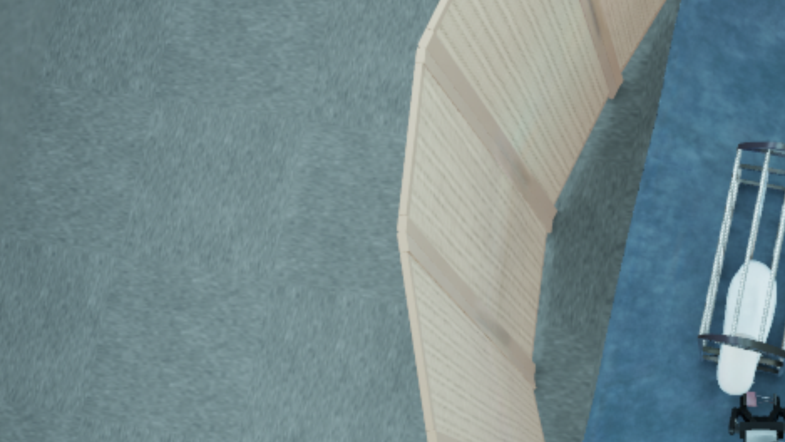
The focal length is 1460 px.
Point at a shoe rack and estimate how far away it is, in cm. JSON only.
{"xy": [760, 349], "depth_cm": 289.9}
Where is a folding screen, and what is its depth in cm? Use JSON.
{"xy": [491, 144], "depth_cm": 323.1}
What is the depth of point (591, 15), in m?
3.596
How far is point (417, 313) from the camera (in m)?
2.495
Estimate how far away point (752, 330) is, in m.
3.100
